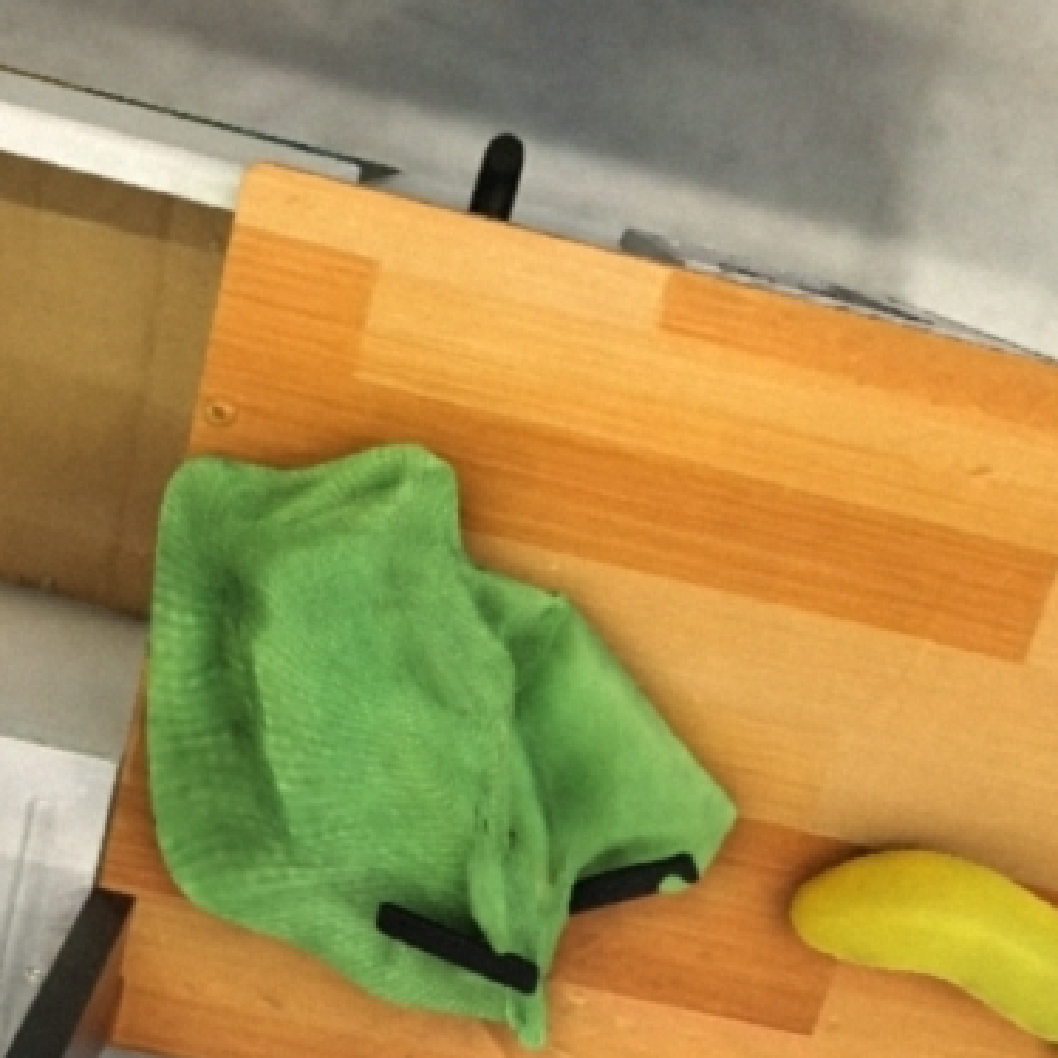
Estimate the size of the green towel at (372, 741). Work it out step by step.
Physical span ≈ 15.5 cm
Opposite edges: (161, 505), (556, 947)
Apparent span = sqrt((556 - 161)^2 + (947 - 505)^2) = 593 px
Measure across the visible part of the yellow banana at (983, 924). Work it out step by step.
Physical span ≈ 3.0 cm
Opposite edges: (955, 984), (1006, 877)
Apparent span = sqrt((1006 - 955)^2 + (984 - 877)^2) = 119 px
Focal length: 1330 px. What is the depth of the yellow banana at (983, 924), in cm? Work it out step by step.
Distance from the camera = focal length * physical span / apparent span = 1330 * 3.0 / 119 = 33.5 cm
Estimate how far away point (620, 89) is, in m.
0.868
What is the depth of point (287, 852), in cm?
33.8
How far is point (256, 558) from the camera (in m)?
0.315
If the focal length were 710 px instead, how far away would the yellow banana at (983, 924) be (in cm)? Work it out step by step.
Distance from the camera = focal length * physical span / apparent span = 710 * 3.0 / 119 = 17.9 cm
